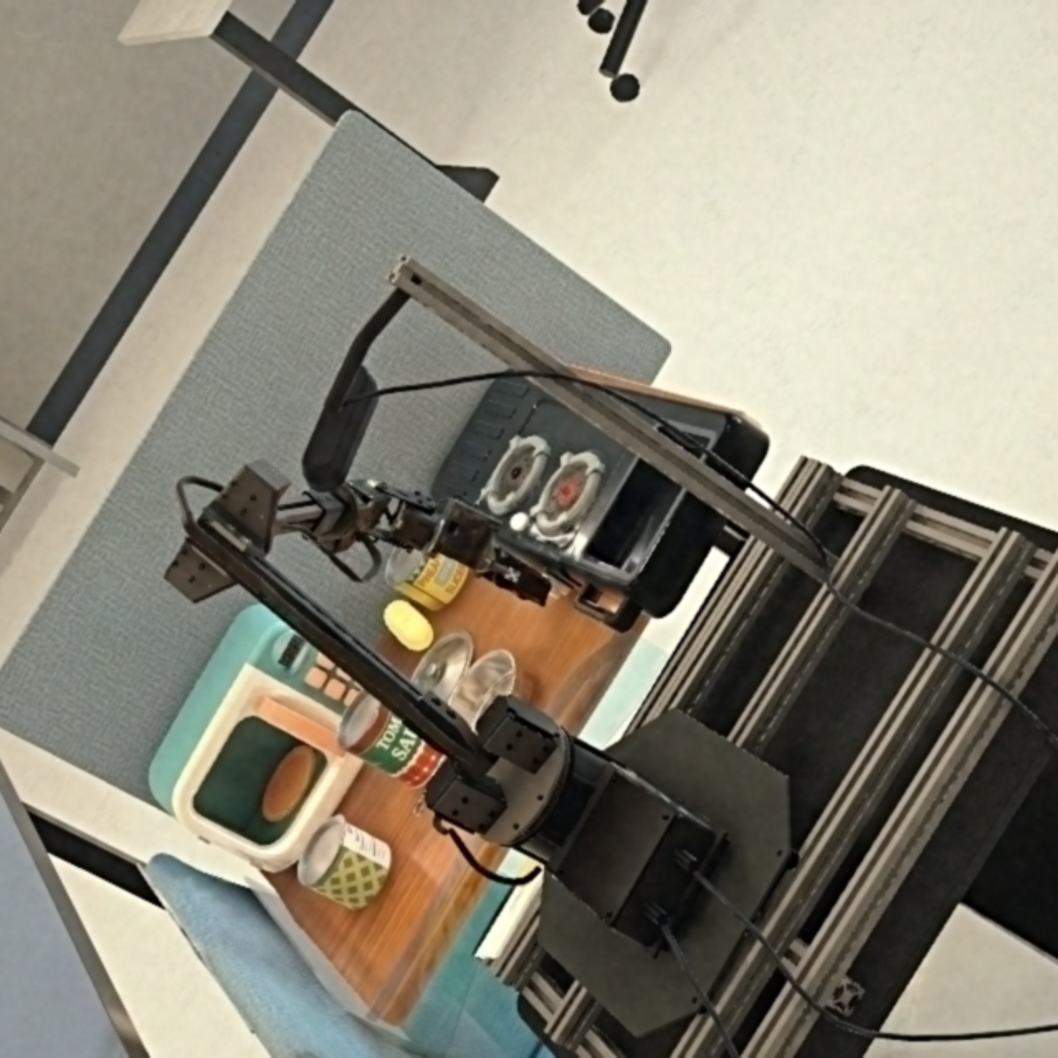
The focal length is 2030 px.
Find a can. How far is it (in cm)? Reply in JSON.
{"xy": [359, 872], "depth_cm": 176.1}
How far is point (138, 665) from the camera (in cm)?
194.6
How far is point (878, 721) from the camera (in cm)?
139.3
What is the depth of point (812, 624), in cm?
144.0
